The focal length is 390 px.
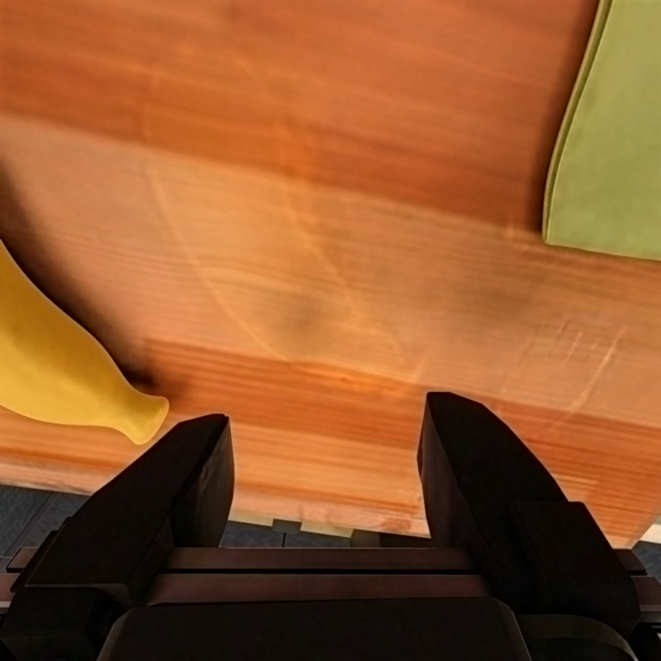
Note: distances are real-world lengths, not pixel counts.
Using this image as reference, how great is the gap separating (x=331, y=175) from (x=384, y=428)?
0.306ft

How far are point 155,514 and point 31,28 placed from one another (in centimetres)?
11.5

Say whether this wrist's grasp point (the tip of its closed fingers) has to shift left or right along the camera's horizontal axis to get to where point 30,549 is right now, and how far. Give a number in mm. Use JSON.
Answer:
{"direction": "left", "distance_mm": 48}

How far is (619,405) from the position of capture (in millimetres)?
146

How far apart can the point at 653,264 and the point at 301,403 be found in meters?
0.122

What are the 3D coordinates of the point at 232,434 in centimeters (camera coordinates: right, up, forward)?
(-3.8, -4.0, 15.3)

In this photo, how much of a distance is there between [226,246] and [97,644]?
0.310 feet

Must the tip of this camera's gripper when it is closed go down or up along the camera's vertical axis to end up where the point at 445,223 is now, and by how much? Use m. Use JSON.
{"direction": "up", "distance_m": 0.057}

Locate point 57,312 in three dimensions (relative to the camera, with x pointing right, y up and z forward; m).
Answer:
(-0.084, 0.005, 0.121)

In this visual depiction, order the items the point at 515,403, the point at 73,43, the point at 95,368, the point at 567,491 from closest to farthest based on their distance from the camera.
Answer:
the point at 73,43 < the point at 95,368 < the point at 515,403 < the point at 567,491

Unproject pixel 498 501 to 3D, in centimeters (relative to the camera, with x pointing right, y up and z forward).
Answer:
(2.8, -2.8, 6.5)

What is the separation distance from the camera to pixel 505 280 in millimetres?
124

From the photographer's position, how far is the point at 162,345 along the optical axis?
0.441 ft

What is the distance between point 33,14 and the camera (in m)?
0.093

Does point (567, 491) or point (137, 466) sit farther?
point (567, 491)

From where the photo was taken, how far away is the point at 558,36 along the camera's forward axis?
0.312 feet

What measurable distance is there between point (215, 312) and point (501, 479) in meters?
0.096

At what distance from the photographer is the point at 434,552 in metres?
0.064

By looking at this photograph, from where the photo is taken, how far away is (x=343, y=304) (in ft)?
0.418

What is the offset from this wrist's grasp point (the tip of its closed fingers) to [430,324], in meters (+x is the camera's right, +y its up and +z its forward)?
(0.034, 0.028, 0.029)

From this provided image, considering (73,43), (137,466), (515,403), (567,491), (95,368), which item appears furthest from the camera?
(567,491)

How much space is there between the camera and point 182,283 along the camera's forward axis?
0.124m

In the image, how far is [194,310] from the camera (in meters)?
0.129

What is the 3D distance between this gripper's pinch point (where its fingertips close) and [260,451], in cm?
6.6

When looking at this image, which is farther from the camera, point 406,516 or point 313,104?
point 406,516

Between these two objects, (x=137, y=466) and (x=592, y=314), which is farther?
(x=592, y=314)
